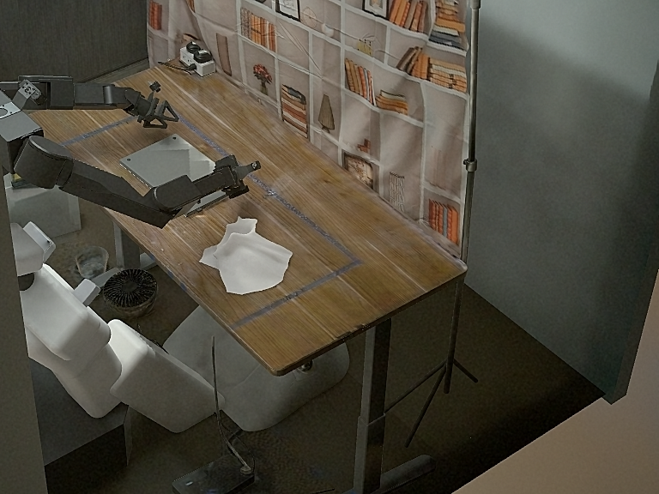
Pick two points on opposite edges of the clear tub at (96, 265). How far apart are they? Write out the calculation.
True span ≈ 12.9 cm
Edge pixels: (78, 267), (108, 254)
Span in pixels = √((108 - 78)² + (267 - 254)²) = 33 px
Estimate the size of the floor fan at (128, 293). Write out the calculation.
True span ≈ 21.2 cm
Edge pixels: (102, 293), (157, 293)
Span in pixels = 157 - 102 = 55 px
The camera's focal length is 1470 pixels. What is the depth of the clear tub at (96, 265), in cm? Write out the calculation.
Depth = focal length × true span / span in pixels = 1470 × 12.9 / 33 = 574.6 cm
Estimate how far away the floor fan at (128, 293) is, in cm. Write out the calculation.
Depth = focal length × true span / span in pixels = 1470 × 21.2 / 55 = 566.6 cm
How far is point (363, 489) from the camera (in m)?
4.828
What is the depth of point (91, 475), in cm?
481.3
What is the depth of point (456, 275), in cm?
445.6
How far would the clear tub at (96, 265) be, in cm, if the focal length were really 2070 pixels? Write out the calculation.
Depth = focal length × true span / span in pixels = 2070 × 12.9 / 33 = 809.2 cm
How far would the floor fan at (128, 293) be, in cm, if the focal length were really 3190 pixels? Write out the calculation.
Depth = focal length × true span / span in pixels = 3190 × 21.2 / 55 = 1229.6 cm
